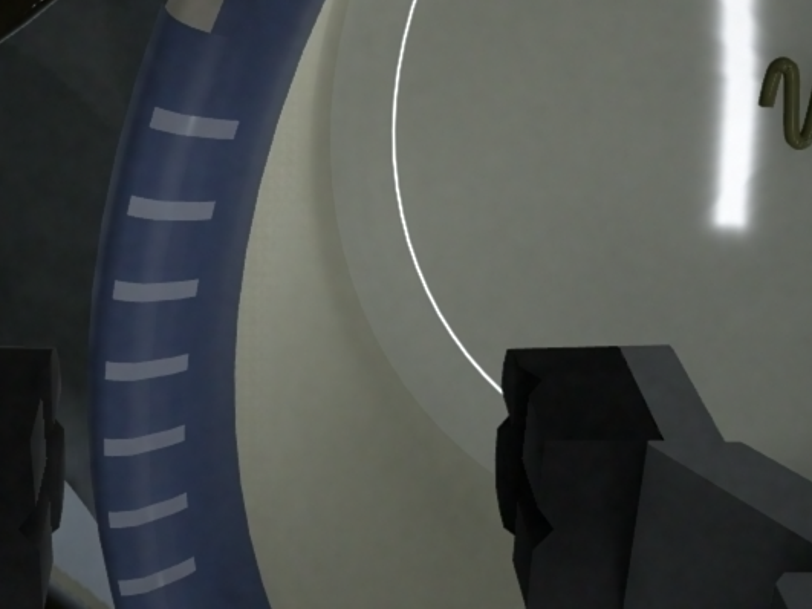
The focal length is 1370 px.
Lining up the fingers on the spot at (248, 525) means moving them 0.3cm to the left and 7.0cm down.
Aligning the TCP with the spot at (101, 476) requires a shift to the left.
Moving straight along its axis, the tool tip reaches the level of the spot at (248, 525) after 6.8cm.
